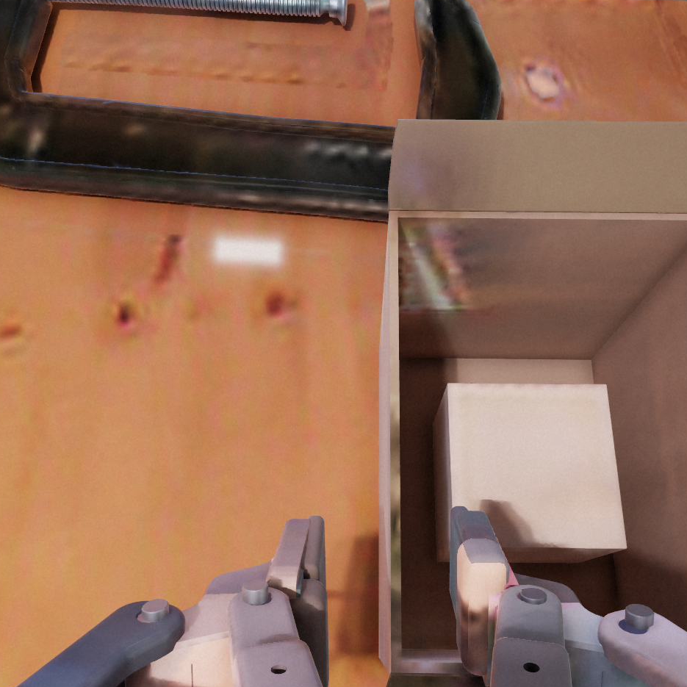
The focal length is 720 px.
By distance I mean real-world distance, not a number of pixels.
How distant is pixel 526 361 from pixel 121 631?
0.24 m

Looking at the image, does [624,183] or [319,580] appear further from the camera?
[624,183]

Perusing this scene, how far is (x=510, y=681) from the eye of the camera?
0.10 m

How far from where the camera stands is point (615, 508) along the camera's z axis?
0.808 feet

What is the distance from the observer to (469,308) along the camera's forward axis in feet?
0.91

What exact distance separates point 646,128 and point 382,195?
0.15m

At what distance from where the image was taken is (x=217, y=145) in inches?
14.23

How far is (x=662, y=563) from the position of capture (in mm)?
248

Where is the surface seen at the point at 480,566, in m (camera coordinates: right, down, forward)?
(0.028, 0.045, 0.145)

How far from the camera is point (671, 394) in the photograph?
243 millimetres

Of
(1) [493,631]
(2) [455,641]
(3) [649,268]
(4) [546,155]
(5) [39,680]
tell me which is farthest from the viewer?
(2) [455,641]

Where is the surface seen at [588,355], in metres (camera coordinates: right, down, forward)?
(0.111, 0.006, 0.324)

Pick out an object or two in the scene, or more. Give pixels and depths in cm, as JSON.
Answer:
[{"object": "small block", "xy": [515, 467], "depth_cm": 25.2}]

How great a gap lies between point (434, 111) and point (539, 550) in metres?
0.22

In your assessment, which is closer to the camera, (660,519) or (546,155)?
(546,155)

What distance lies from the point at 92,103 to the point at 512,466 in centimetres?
27.6

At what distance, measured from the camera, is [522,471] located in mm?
252

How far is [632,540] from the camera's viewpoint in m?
0.28
